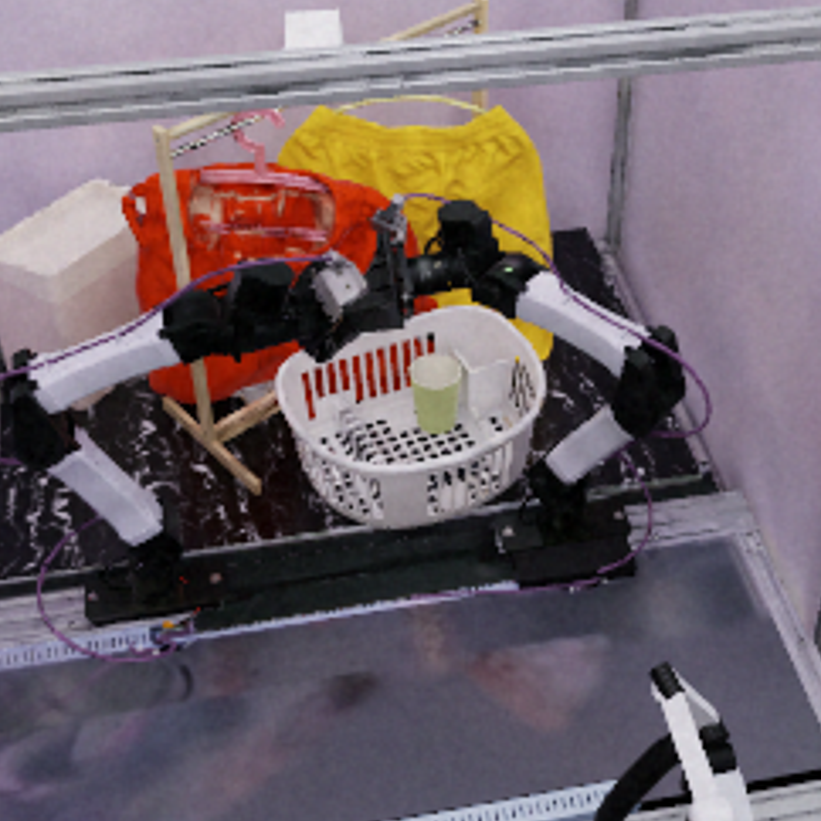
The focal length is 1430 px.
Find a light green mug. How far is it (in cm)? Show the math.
Pixel: (435, 381)
Endpoints: (435, 353), (435, 434)
Size in pixels = 434 - 353 = 81 px
True size ≈ 13.2 cm
Distance = focal length × true size / size in pixels = 1430 × 13.2 / 81 = 233.0 cm
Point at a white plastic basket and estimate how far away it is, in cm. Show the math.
Pixel: (483, 357)
Endpoints: (299, 459), (546, 379)
Size in pixels = √((546 - 299)² + (459 - 379)²) = 260 px
True size ≈ 40.4 cm
Distance = focal length × true size / size in pixels = 1430 × 40.4 / 260 = 222.2 cm
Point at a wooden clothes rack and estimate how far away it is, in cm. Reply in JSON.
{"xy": [242, 422], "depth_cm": 236.6}
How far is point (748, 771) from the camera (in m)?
1.904
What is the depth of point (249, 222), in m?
2.168
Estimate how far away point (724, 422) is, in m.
2.345
